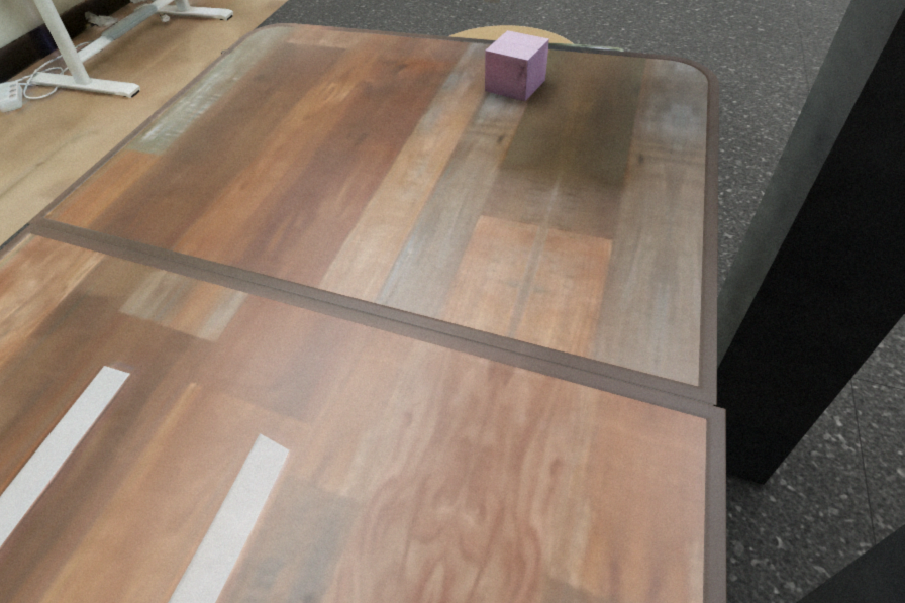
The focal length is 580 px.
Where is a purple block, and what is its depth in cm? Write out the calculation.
Pixel: (503, 73)
Edges: (508, 96), (521, 33)
Span in pixels = √((521 − 508)² + (96 − 33)²) = 64 px
Physical span ≈ 6.9 cm
Distance from the camera = focal length × physical span / span in pixels = 580 × 6.9 / 64 = 62.5 cm
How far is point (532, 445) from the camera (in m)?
0.355
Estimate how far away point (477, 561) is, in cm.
31.3
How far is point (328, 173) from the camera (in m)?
0.571
